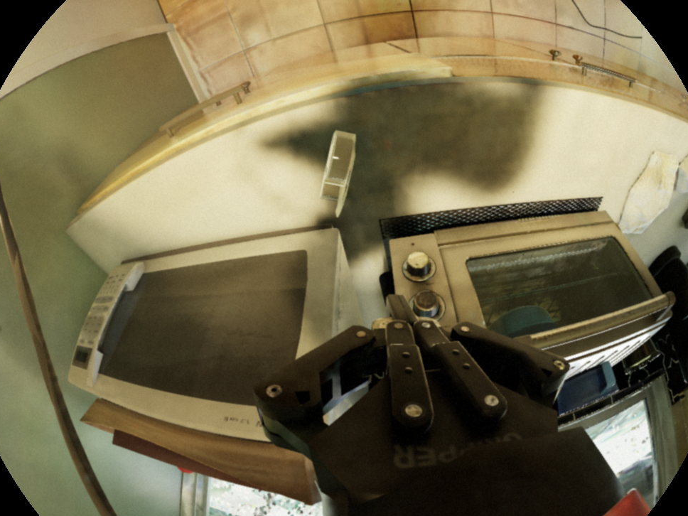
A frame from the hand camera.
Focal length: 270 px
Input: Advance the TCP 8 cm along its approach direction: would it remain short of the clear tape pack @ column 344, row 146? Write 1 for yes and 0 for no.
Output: 1
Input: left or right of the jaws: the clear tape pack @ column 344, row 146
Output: From what I can see, left.
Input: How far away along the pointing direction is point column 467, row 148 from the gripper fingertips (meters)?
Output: 0.180 m ahead.
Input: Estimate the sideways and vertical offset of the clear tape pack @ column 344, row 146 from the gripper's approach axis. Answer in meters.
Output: The gripper should go 0.031 m to the left and 0.118 m up.
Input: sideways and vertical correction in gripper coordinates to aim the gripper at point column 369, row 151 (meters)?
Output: The alignment correction needed for point column 369, row 151 in gripper coordinates is 0.001 m to the right and 0.121 m up.
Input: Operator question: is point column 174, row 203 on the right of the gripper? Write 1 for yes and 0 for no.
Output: 0
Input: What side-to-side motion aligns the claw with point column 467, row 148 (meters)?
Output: 0.128 m to the right, approximately.
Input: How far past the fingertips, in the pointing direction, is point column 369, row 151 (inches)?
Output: Roughly 7.5 in ahead of the tips.
